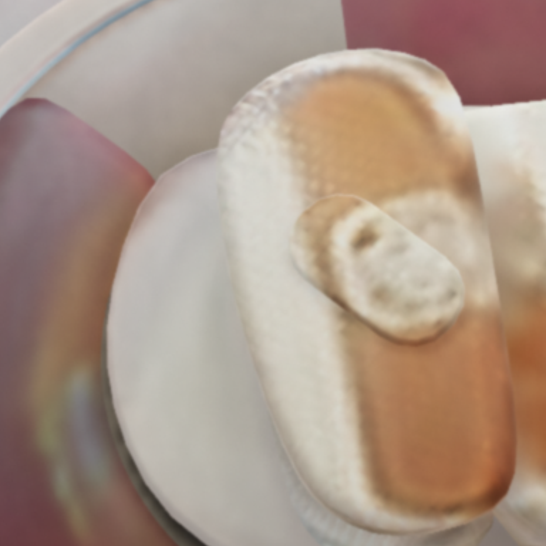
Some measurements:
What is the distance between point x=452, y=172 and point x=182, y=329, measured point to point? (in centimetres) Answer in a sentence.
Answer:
Going straight from point x=452, y=172 to point x=182, y=329 covers 6.3 cm.
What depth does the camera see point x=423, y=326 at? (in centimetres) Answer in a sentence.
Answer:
From where the picture was taken, point x=423, y=326 is about 19.4 cm away.
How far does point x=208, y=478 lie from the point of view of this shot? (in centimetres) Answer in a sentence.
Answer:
Looking through the camera, point x=208, y=478 is about 21.8 cm away.
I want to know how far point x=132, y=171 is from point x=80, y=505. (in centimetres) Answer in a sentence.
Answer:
The vector from point x=132, y=171 to point x=80, y=505 has a length of 7.6 cm.
